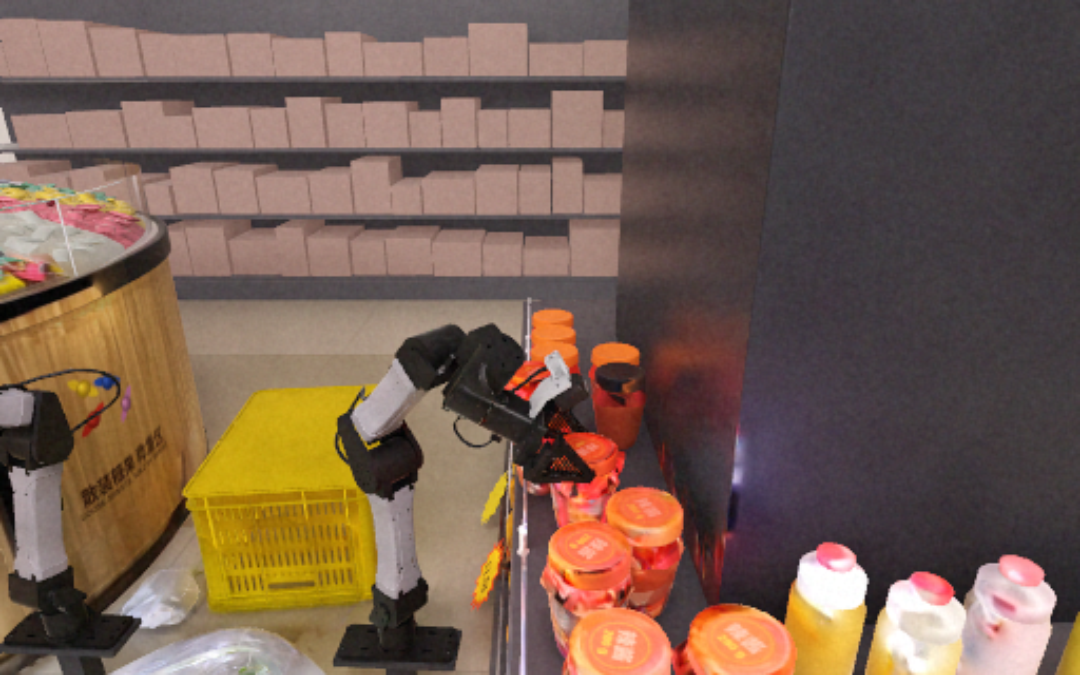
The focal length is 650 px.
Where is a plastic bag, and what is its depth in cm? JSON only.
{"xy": [165, 602], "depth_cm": 134.9}
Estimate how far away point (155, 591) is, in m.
1.374
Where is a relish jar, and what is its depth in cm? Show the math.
Position in the image: (619, 420)
Endpoints: (593, 407), (644, 407)
Size in the image = 644 − 593 = 51 px
Physical size ≈ 8.5 cm
Distance = focal length × physical size / size in the image = 650 × 8.5 / 51 = 108.3 cm
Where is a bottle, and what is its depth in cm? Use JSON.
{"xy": [908, 638], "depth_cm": 57.0}
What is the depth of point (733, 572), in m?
0.716
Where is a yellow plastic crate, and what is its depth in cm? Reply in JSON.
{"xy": [281, 454], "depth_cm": 144.0}
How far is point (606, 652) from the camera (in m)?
0.543
